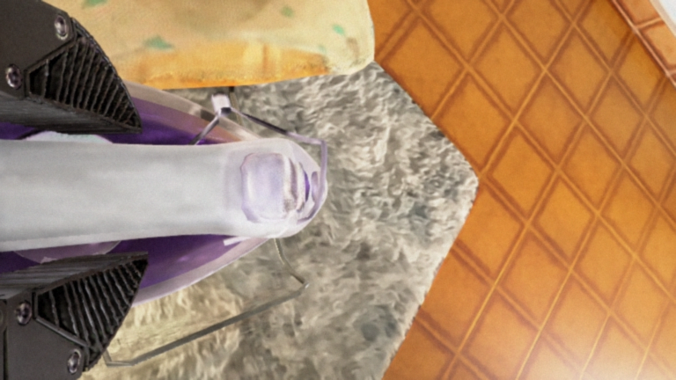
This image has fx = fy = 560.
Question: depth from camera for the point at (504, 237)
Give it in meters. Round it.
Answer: 1.48

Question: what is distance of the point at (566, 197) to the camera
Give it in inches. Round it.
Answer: 63

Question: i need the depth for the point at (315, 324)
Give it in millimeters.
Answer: 1178

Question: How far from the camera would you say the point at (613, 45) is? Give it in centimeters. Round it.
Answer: 175

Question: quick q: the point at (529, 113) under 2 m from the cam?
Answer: Yes

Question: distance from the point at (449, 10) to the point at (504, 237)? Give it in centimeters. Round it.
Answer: 61

